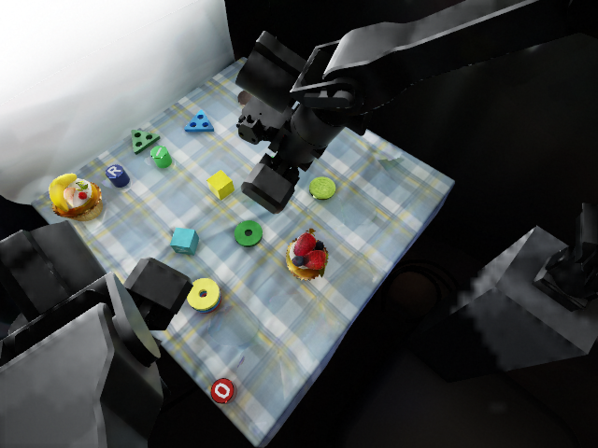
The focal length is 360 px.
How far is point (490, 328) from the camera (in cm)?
61.4
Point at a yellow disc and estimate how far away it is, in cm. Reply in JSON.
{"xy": [204, 285], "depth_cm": 50.0}
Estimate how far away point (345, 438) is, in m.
0.874
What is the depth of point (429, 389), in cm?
92.7
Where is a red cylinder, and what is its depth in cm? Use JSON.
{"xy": [219, 388], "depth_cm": 43.2}
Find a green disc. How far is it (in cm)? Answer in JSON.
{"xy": [256, 232], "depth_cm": 55.7}
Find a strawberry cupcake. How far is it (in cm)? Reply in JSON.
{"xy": [314, 259], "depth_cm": 47.2}
